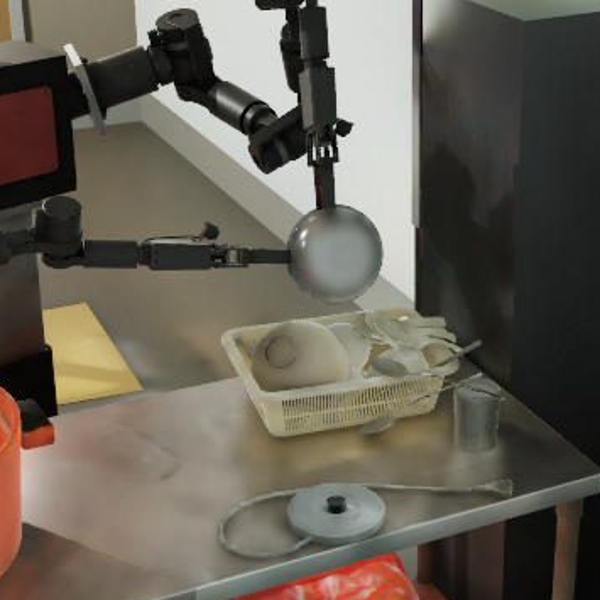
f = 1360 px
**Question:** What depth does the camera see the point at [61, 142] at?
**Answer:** 8 ft

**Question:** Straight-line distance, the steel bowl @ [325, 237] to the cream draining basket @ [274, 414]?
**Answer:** 1 ft

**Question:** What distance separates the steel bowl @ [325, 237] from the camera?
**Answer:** 7 ft

